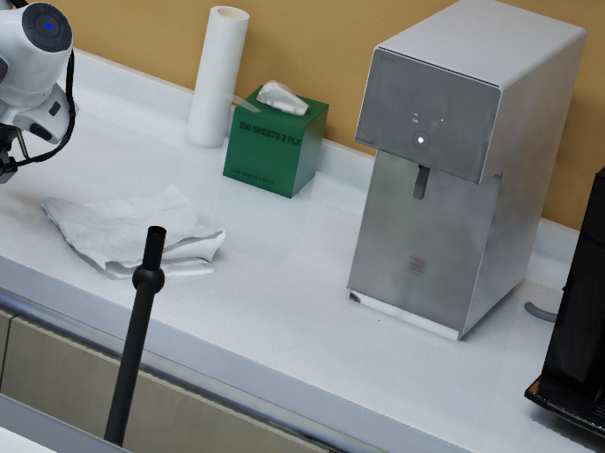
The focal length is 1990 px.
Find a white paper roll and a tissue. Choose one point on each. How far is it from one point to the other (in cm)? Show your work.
White paper roll: at (232, 22), depth ≈ 298.7 cm
Tissue: at (272, 96), depth ≈ 294.7 cm
Offset across the image ≈ 12.7 cm
Depth offset = 298.7 - 294.7 = 4.0 cm
Straight-line distance = √(offset across the image² + depth offset²) = √(12.7² + 4.0²) = 13.3 cm
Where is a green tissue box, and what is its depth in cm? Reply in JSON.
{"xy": [283, 161], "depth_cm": 293.2}
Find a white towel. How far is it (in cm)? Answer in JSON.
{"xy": [109, 237], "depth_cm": 267.7}
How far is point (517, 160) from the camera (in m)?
2.56
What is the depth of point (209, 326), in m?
2.53
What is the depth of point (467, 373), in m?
2.54
